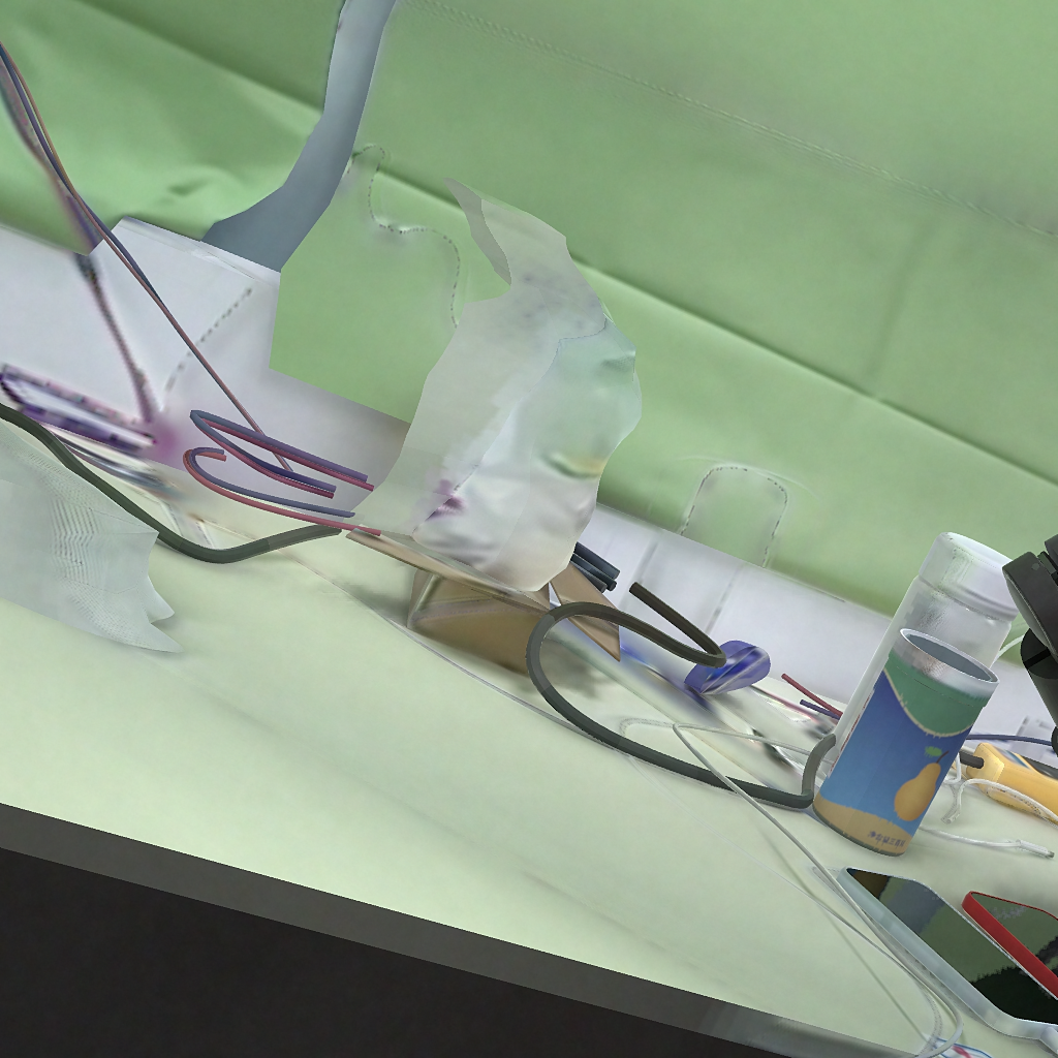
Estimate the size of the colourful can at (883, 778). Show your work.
Physical size ≈ 9.9 cm
Endpoints: (851, 840), (929, 694)
Size in the image = √((929 - 851)² + (840 - 694)²) = 166 px
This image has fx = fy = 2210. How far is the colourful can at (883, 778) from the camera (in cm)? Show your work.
Distance = focal length × physical size / size in the image = 2210 × 9.9 / 166 = 131.8 cm
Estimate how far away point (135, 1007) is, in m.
1.533
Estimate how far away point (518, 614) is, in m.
1.309
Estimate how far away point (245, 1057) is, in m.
1.574
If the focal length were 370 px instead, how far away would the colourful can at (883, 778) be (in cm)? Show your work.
Distance = focal length × physical size / size in the image = 370 × 9.9 / 166 = 22.1 cm
